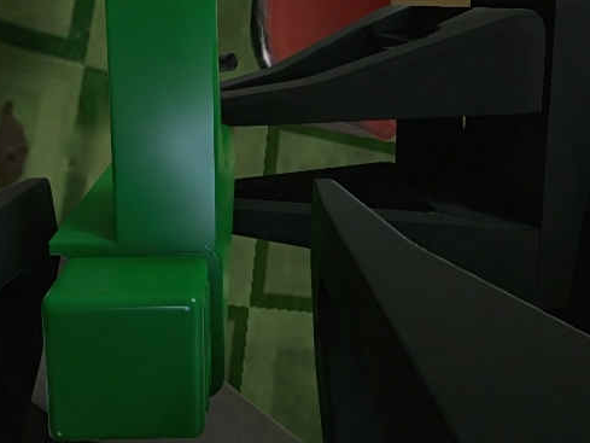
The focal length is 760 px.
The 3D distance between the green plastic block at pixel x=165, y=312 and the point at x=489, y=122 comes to sixteen centimetres.
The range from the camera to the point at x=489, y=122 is twenty-one centimetres.
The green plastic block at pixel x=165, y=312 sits seven centimetres from the camera.
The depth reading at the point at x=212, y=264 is eight centimetres.
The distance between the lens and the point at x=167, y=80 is eight centimetres.
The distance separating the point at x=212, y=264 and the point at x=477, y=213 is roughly ten centimetres.
